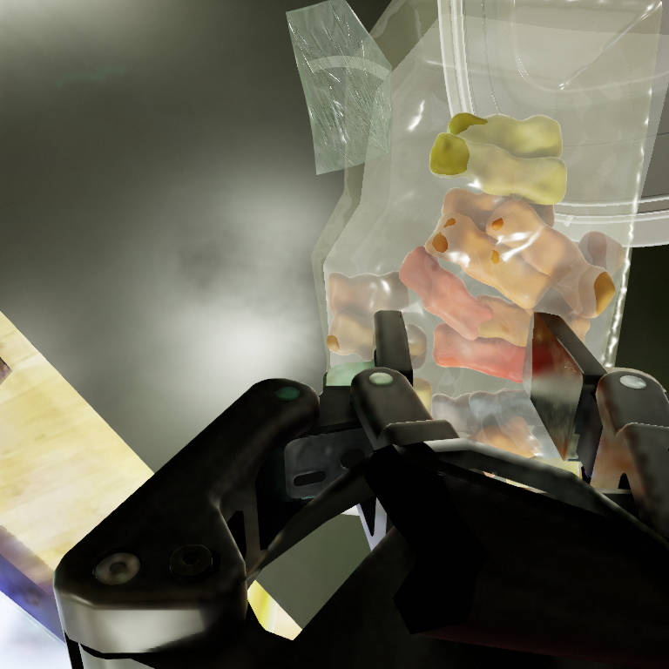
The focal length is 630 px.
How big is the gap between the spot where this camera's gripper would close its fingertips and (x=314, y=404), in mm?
66

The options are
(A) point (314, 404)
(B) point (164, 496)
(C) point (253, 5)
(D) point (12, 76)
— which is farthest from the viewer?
(D) point (12, 76)

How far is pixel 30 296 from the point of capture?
37.6cm

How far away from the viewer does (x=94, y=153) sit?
12.90 inches

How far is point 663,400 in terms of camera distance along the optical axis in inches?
4.58

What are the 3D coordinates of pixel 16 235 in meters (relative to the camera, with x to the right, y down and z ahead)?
(-0.180, -0.056, 0.355)

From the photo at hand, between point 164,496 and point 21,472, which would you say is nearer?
point 164,496

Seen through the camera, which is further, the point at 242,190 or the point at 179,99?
the point at 242,190

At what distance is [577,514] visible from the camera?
0.021m

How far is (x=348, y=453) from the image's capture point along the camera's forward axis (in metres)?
0.120

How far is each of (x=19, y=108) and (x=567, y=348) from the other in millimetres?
300

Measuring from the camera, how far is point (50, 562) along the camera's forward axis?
5.429 feet

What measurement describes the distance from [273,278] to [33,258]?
0.458 ft

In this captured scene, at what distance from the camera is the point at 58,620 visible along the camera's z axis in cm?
165.1

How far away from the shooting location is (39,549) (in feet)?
5.348

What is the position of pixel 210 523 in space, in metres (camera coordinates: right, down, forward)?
(-0.017, 0.026, 0.085)

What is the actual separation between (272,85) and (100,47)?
84mm

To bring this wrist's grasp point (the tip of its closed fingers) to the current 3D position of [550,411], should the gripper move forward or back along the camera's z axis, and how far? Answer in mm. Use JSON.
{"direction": "back", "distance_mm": 20}

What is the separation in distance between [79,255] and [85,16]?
0.415ft

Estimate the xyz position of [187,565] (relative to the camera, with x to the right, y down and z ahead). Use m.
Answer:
(-0.018, 0.028, 0.076)

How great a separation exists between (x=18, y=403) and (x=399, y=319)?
4.667 ft

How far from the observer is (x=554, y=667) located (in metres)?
0.068

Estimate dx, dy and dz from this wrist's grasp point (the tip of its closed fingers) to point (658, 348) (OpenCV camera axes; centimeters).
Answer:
(15.4, 0.6, 19.5)

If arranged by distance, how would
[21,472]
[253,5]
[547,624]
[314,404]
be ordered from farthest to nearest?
[21,472] > [253,5] > [314,404] > [547,624]

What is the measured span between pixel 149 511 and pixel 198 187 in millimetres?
271

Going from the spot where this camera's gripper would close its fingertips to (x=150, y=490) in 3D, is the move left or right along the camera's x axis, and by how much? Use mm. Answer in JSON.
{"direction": "left", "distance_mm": 61}
